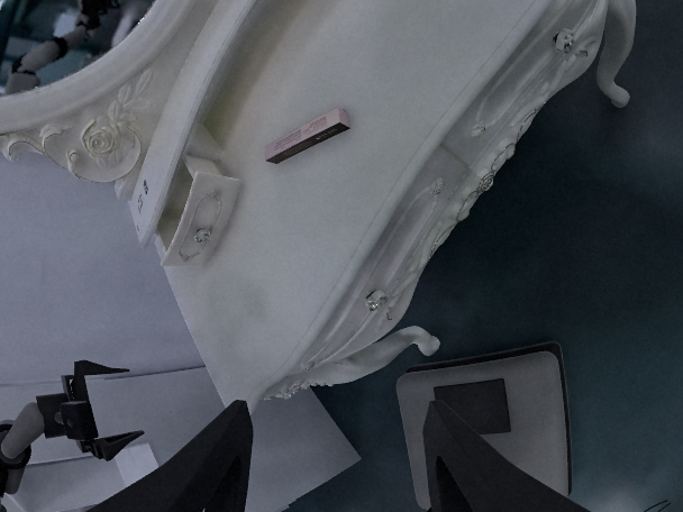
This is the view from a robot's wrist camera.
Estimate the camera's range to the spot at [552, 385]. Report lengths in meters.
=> I'd say 0.672 meters.
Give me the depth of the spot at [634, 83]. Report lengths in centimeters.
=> Roughly 66.0 centimeters from the viewpoint.
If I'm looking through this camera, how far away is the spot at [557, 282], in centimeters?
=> Somewhere near 83.7 centimeters.
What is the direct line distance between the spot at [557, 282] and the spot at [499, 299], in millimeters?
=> They're about 186 millimeters apart.
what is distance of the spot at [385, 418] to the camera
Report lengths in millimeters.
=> I'd estimate 1169 millimeters.
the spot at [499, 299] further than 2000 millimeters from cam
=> No.
